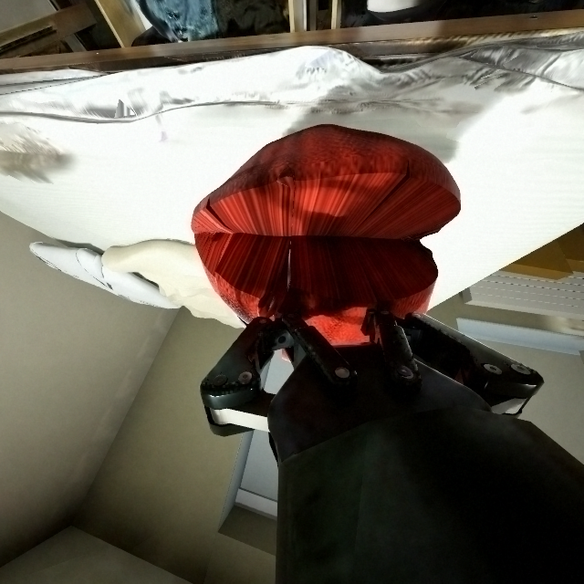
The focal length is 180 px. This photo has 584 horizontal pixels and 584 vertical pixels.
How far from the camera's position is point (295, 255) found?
166mm

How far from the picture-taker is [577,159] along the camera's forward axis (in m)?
0.270

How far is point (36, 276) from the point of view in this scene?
999 mm

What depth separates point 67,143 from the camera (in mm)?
432

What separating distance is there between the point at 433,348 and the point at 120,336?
2034 millimetres

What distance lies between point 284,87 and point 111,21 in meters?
0.774

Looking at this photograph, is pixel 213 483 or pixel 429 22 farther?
pixel 213 483

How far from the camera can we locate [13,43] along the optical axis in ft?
2.627

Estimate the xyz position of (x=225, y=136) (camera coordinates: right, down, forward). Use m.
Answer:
(-0.130, -0.305, 0.351)

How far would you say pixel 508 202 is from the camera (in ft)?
1.074

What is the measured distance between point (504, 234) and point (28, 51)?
1.984 meters

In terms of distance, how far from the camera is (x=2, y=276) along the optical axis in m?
0.893

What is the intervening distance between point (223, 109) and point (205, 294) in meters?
0.954

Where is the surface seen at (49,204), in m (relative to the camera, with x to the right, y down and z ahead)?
(-0.854, -0.307, 0.631)

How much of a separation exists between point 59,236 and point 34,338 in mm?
654

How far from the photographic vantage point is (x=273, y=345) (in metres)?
0.118

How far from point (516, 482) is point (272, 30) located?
3.216ft

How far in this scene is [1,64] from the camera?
55.2 cm

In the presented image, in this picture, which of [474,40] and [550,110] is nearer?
[550,110]

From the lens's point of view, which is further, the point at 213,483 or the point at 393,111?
the point at 213,483

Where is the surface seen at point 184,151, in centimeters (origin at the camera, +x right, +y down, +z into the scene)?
(-22.8, -30.0, 38.0)

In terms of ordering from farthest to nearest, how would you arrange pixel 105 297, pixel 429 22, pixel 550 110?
1. pixel 105 297
2. pixel 429 22
3. pixel 550 110

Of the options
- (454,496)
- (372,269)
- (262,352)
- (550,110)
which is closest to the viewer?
(454,496)
